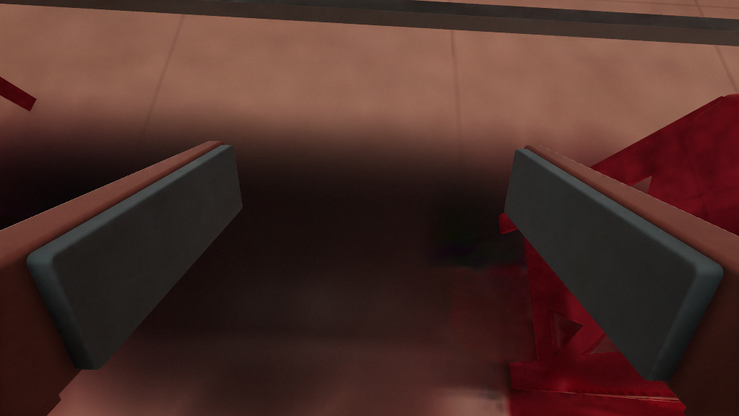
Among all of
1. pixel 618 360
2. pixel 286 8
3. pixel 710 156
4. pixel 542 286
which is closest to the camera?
pixel 710 156

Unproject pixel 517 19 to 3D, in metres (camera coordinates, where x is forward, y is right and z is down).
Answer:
(0.766, 0.333, -0.422)

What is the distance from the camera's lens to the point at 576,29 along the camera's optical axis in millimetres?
782

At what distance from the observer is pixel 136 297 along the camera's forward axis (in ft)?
0.187

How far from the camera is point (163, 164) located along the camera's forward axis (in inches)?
2.93

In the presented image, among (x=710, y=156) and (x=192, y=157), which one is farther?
(x=710, y=156)

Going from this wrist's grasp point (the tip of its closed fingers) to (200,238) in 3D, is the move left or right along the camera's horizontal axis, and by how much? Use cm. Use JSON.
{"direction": "left", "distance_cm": 4.0}

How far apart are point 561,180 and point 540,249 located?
0.057 feet

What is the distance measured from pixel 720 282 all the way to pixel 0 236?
3.57 inches

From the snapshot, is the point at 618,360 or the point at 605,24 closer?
the point at 618,360

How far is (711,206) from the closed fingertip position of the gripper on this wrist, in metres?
0.418

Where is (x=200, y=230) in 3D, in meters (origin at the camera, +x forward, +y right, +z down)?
(0.078, -0.039, 0.005)

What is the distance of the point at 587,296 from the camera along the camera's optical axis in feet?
0.204

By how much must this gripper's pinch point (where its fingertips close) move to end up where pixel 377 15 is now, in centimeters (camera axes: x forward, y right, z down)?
(65.9, 1.7, -42.0)

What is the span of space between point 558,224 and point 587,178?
11 mm

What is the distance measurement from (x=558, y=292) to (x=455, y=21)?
2.010 feet

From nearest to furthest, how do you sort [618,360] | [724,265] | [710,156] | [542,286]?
[724,265] < [710,156] < [618,360] < [542,286]

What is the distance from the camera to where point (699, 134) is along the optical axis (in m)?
0.364

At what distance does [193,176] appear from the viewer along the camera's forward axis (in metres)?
0.075

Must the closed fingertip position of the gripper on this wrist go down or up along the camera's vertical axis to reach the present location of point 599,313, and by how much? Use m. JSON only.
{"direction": "down", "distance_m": 0.032}

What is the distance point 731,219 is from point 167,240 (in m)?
0.465

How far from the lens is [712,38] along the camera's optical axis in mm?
789

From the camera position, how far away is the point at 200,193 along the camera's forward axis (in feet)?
0.255

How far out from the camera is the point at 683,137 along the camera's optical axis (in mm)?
382

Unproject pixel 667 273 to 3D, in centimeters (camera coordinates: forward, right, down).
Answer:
(4.5, 4.0, 0.9)

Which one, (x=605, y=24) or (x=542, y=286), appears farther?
(x=605, y=24)

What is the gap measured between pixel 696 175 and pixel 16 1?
1298 mm
